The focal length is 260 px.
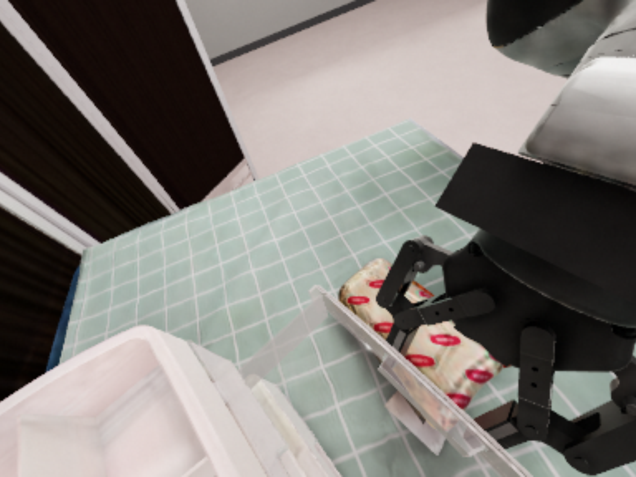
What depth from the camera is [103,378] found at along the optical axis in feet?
0.35

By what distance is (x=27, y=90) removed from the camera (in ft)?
1.72

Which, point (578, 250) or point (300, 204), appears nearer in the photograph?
point (578, 250)

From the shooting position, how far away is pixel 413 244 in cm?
18.6

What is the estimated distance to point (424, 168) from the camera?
46.0cm

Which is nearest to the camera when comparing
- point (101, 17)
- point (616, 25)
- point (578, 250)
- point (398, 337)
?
point (578, 250)

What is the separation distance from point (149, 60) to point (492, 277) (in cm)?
117.9

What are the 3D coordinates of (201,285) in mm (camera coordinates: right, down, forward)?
(-186, 74, 380)

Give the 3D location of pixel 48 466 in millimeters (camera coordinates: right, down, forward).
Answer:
(-104, 88, 85)

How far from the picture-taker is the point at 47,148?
1.685 ft

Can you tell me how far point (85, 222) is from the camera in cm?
53.7

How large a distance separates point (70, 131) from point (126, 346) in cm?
85.9

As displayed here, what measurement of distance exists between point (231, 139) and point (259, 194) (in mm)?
972

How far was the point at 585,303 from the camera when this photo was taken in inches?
4.74

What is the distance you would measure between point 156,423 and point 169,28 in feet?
4.05

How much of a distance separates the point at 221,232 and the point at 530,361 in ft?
1.34

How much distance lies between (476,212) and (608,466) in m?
0.15

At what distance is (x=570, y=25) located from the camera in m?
0.15

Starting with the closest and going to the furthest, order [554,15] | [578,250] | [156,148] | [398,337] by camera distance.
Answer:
[578,250]
[554,15]
[398,337]
[156,148]

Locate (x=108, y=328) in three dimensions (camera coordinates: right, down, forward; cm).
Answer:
(-32.3, 13.8, 35.3)

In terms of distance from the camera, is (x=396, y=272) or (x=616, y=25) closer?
(x=616, y=25)

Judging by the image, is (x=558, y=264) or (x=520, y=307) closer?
(x=558, y=264)

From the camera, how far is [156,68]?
87.1 cm
